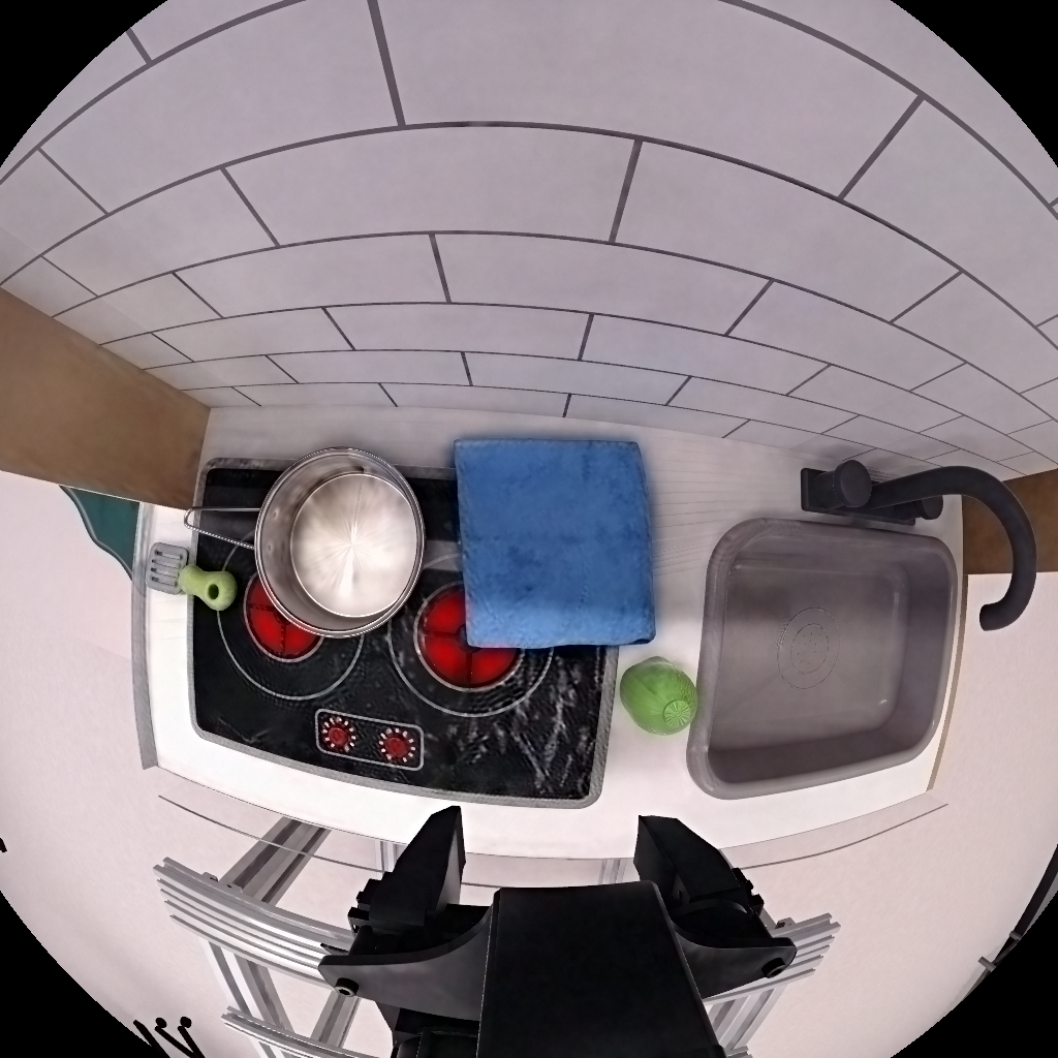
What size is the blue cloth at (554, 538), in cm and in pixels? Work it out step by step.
True size ~ 11.1 cm
Opposite edges: (550, 439), (559, 645)
Size in the image = sqrt((559 - 550)**2 + (645 - 439)**2) = 206 px
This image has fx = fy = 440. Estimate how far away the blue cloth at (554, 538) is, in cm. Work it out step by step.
Distance from the camera = focal length * true size / size in the image = 440 * 11.1 / 206 = 23.7 cm
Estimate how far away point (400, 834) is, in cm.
22.2
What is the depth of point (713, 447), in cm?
24.7
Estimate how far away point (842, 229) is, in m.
0.072
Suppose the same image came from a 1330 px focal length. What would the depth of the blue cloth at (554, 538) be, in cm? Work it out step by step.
Distance from the camera = focal length * true size / size in the image = 1330 * 11.1 / 206 = 71.7 cm
